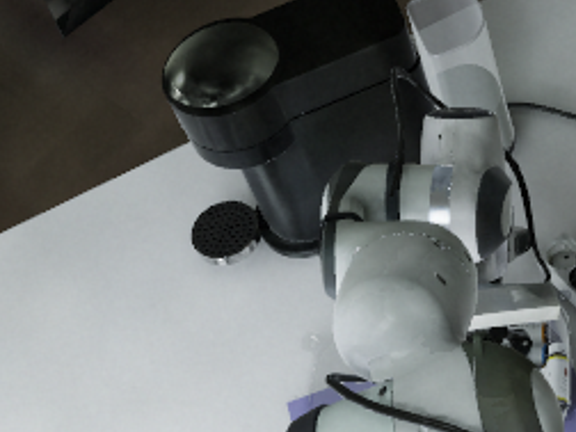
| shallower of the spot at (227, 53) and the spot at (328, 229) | the spot at (328, 229) |
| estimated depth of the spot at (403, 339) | 1.2 m |
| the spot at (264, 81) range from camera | 1.7 m |
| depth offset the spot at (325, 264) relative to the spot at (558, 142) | -0.6 m |
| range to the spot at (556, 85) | 2.0 m |
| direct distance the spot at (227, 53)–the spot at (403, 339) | 0.6 m |
